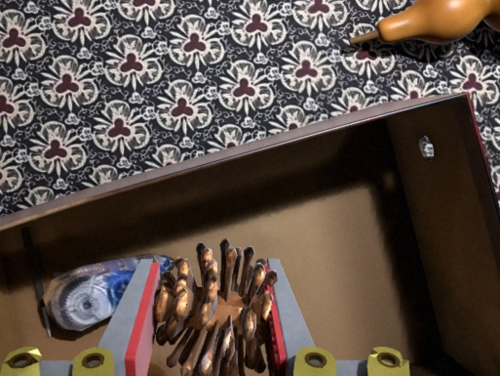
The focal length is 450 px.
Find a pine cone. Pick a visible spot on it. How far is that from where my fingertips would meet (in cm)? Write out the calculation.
Where the fingertips would meet: pixel (209, 285), depth ≈ 18.8 cm
Pine cone: pixel (180, 312), depth ≈ 15.4 cm
Ahead = object depth − fingertip depth = 15.4 − 18.8 = -3.4 cm
Right of the fingertips ≈ -0.9 cm
Down from the fingertips ≈ -0.1 cm
Total distance = √(ahead² + right² + down²) = √((-3.4)² + (-0.9)² + (-0.1)²) = 3.5 cm
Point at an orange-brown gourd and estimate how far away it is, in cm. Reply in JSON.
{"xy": [487, 1], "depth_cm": 31.4}
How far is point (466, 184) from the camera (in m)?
0.267
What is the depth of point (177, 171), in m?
0.233
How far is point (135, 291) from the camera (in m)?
0.163
